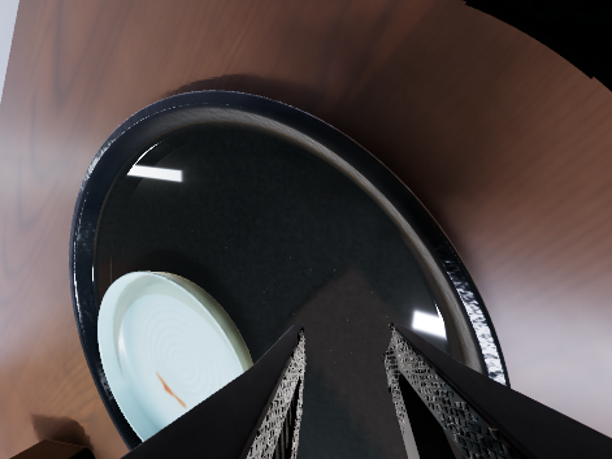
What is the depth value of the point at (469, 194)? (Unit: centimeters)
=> From where the picture was taken, the point at (469, 194) is about 10.9cm away.
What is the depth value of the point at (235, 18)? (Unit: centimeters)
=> From where the picture was taken, the point at (235, 18) is about 14.6cm away.
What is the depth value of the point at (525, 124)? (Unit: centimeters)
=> From where the picture was taken, the point at (525, 124) is about 9.2cm away.
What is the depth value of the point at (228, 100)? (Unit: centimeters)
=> From where the picture was taken, the point at (228, 100) is about 13.0cm away.
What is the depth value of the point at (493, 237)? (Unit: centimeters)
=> From where the picture was taken, the point at (493, 237) is about 10.9cm away.
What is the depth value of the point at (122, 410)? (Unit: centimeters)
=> From where the picture was taken, the point at (122, 410) is about 27.7cm away.
